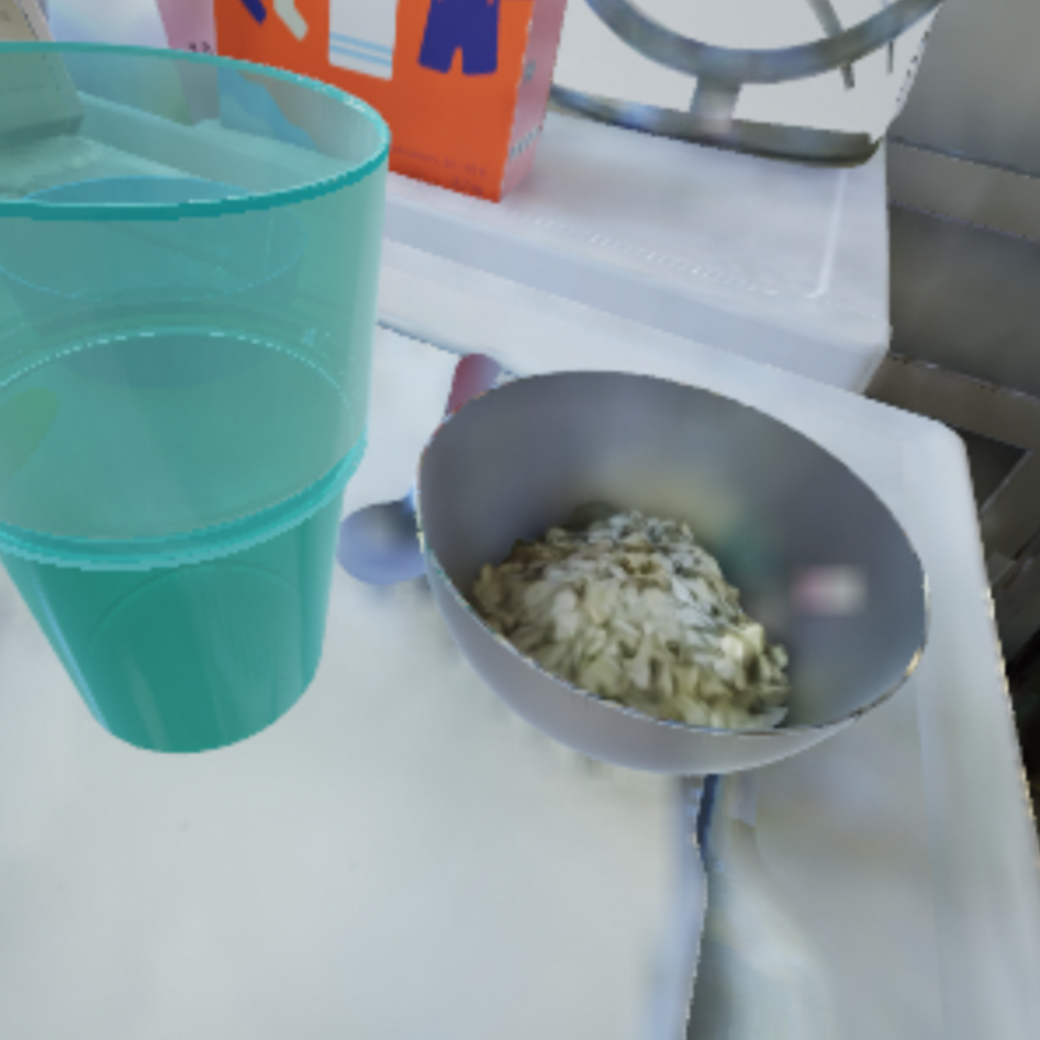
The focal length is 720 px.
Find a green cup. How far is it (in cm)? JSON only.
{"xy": [211, 316], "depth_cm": 9.6}
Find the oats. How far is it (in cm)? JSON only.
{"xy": [747, 702], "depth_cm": 18.1}
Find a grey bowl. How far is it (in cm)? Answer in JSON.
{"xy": [821, 544], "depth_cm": 20.2}
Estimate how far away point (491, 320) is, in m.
0.371
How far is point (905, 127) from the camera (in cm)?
107.5
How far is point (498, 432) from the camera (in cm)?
21.5
